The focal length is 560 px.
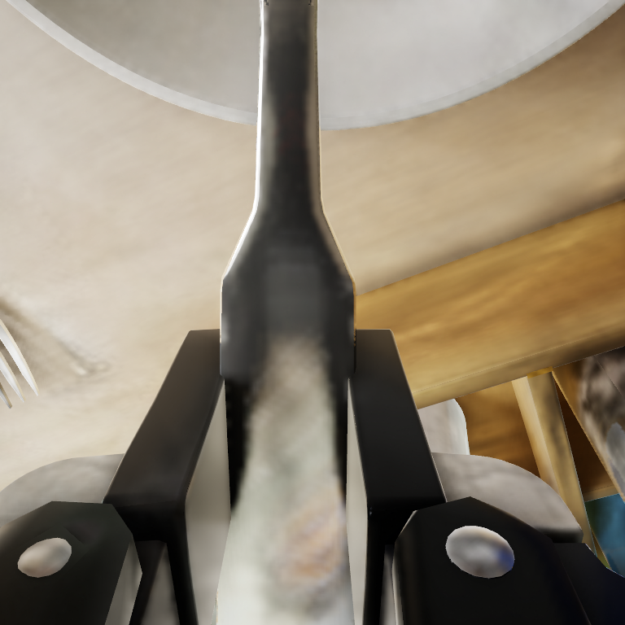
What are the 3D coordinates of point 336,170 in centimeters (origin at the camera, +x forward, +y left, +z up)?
(16.2, -0.7, 4.1)

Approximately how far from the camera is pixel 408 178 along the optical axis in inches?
6.43

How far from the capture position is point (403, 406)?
0.06 m

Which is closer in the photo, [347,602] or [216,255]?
[347,602]

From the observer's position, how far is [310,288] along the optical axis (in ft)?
0.20

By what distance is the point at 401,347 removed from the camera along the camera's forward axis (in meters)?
0.15

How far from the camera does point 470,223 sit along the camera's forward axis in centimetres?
17.2

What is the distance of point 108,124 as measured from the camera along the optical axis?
154mm

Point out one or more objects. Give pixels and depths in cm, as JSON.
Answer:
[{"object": "fork", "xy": [19, 358], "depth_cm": 18.7}]

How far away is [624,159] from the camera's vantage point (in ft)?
0.53

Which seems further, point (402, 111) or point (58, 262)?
point (58, 262)

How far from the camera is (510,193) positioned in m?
0.17

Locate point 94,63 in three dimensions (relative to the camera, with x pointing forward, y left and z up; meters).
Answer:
(0.094, 0.037, 0.042)

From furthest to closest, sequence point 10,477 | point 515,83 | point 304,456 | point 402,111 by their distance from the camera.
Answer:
1. point 10,477
2. point 515,83
3. point 402,111
4. point 304,456

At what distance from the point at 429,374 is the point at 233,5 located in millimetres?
95

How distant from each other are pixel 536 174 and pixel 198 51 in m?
0.11

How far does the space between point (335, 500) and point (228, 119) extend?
0.07m

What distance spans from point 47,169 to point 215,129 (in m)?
0.05
